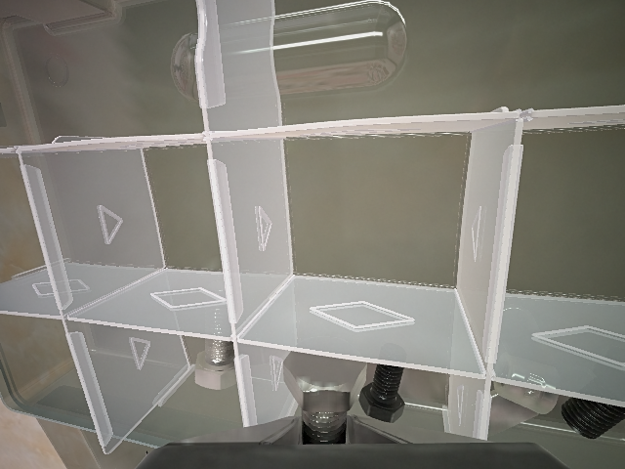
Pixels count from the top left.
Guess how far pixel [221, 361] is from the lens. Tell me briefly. 6.2 inches, roughly.
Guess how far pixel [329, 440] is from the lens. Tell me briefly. 4.1 inches, roughly.
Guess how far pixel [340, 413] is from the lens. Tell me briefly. 4.1 inches, roughly.
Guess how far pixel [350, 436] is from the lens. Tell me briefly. 4.3 inches, roughly.
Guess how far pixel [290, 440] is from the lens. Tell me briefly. 3.3 inches, roughly.
